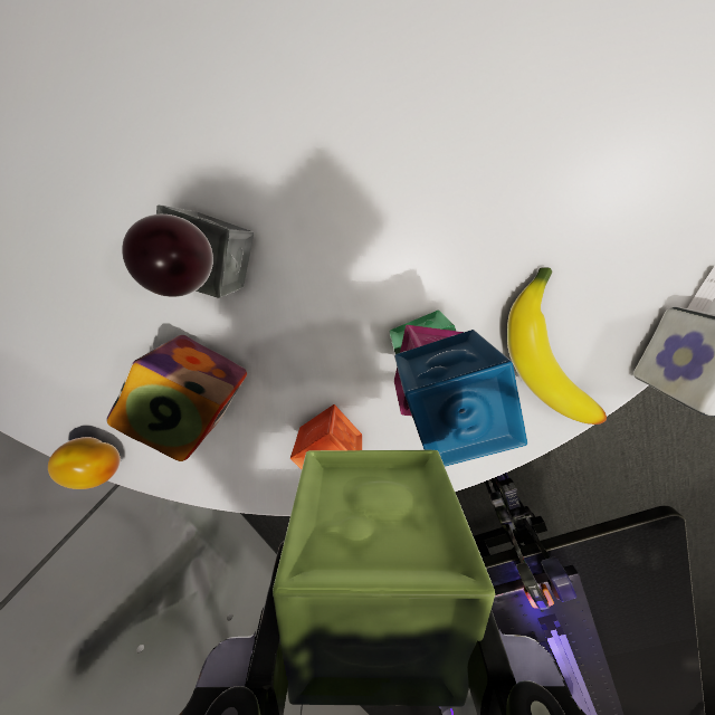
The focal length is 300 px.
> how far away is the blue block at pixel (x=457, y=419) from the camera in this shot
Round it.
The blue block at pixel (x=457, y=419) sits about 16 centimetres away.
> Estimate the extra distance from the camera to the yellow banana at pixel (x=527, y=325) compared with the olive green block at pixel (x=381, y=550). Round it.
It's 19 centimetres deeper.
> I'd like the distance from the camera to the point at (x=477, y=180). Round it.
26 centimetres.
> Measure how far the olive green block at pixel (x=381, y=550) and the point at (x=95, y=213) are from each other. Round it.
35 centimetres
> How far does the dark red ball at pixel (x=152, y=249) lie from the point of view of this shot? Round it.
18 centimetres or so.
